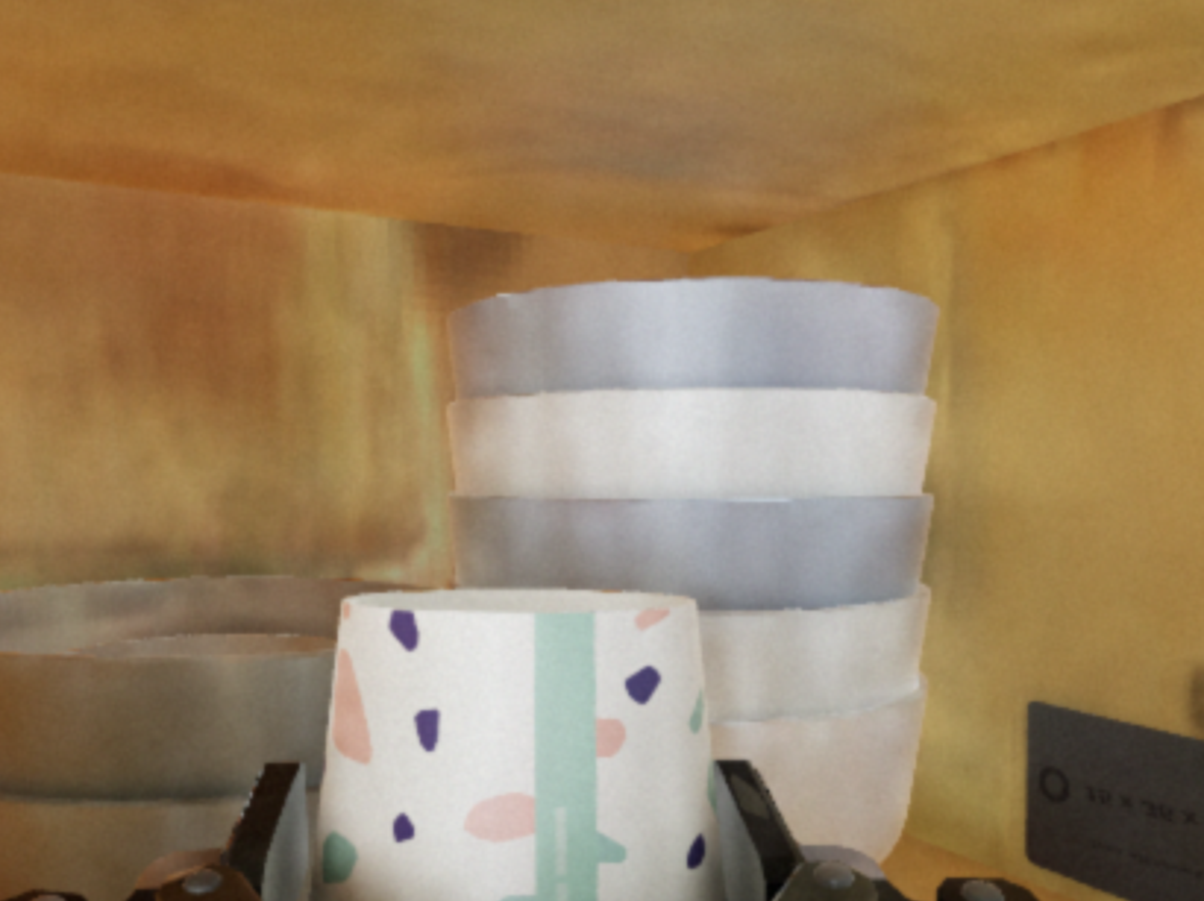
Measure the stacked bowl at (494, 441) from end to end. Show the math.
Actual size: about 15.7 cm
Edges: (449, 443), (930, 443)
Size in the image = 930 - 449 = 481 px
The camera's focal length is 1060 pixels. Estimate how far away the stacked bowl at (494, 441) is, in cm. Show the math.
Depth = focal length * actual size / size in the image = 1060 * 15.7 / 481 = 34.6 cm
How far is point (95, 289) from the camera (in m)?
0.41
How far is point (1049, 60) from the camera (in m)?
0.28
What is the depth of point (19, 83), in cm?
29.9
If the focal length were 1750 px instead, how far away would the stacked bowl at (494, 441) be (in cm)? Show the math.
Depth = focal length * actual size / size in the image = 1750 * 15.7 / 481 = 57.1 cm
